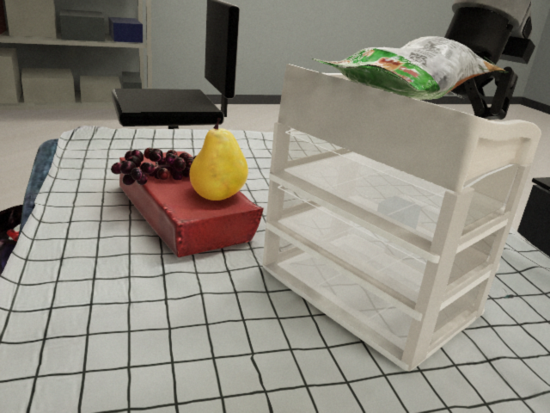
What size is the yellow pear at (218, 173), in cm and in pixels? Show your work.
Actual span ≈ 8.6 cm
Opposite edges: (206, 198), (235, 139)
Span in pixels = √((235 - 206)² + (198 - 139)²) = 66 px
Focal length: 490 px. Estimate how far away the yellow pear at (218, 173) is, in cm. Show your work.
Depth = focal length × actual span / span in pixels = 490 × 8.6 / 66 = 63.8 cm
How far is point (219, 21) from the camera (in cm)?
212.1
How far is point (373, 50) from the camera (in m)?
0.461
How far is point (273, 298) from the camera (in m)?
0.556
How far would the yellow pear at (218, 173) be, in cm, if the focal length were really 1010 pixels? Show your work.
Depth = focal length × actual span / span in pixels = 1010 × 8.6 / 66 = 131.6 cm
